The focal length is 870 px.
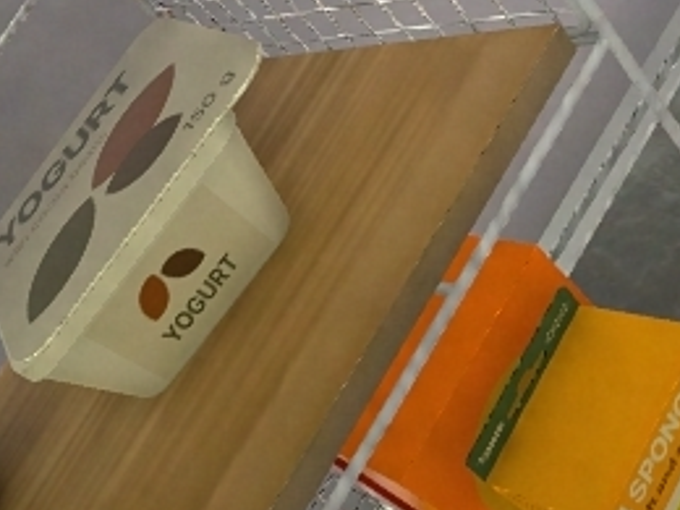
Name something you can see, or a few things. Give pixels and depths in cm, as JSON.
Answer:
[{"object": "cream container", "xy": [119, 270], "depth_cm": 21.3}, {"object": "white wire shelf rack", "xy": [241, 464], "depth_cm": 20.5}]

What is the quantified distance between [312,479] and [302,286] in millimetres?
54

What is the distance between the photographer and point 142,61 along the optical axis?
275 millimetres

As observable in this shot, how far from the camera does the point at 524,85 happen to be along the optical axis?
216 millimetres

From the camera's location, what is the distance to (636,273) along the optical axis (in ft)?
1.602

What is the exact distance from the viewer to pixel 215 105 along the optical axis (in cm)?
21.7

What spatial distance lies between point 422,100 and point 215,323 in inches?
3.21

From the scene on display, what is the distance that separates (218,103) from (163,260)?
0.042 metres

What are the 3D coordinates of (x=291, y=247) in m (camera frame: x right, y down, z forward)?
(-0.014, -0.002, 0.242)

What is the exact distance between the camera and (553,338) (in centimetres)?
32.0

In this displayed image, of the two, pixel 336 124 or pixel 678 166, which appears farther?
pixel 678 166

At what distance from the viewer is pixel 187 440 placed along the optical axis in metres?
0.224

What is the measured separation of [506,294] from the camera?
0.331m

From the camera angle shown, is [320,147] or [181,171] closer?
[181,171]

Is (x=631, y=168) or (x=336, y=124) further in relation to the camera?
(x=631, y=168)

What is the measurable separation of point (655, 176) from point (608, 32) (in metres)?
0.318

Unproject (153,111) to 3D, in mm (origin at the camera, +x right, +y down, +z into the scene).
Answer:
(-53, -41, 245)

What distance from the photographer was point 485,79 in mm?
227
